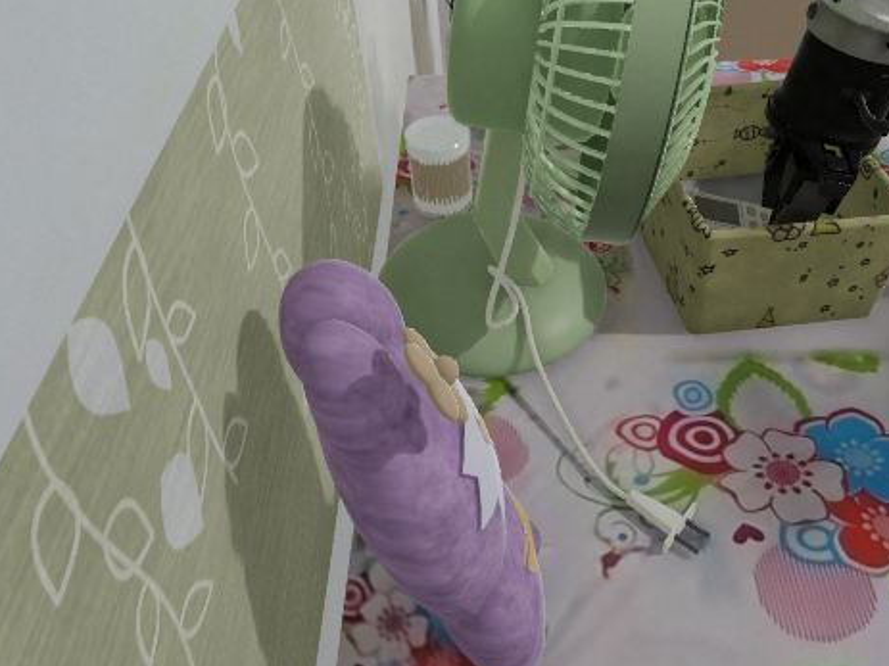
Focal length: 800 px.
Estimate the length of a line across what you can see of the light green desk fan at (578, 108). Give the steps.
Physical span: about 13.8 cm
Edge pixels: (447, 74), (694, 139)
Apparent span = sqrt((694 - 447)^2 + (139 - 74)^2) = 255 px
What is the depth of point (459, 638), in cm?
38.8
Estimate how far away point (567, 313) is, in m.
0.599
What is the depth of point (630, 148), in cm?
38.9
